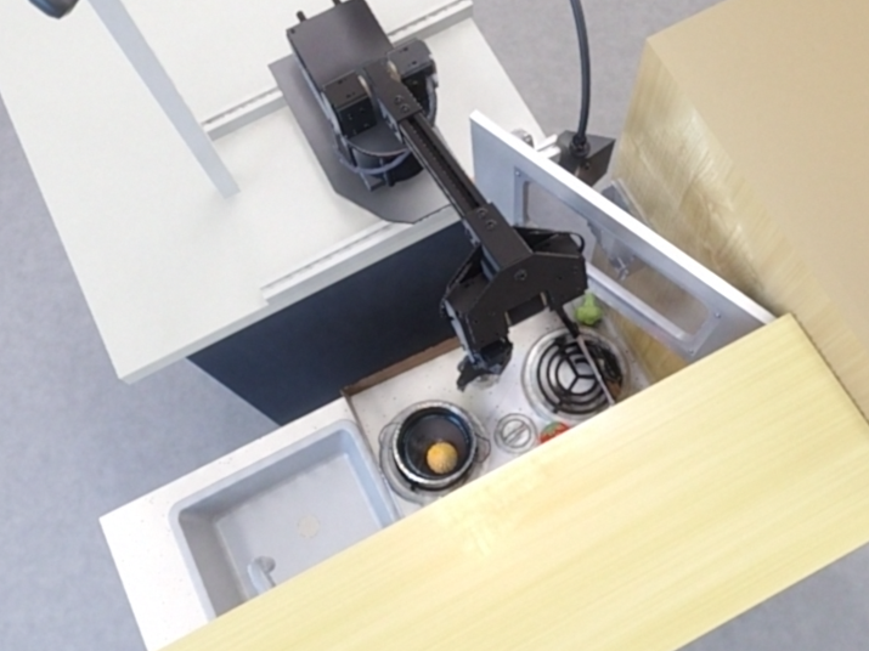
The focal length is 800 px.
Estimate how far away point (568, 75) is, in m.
1.84
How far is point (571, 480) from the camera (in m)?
0.57
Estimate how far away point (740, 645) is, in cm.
147.7
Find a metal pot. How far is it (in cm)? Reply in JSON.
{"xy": [412, 448], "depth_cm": 98.3}
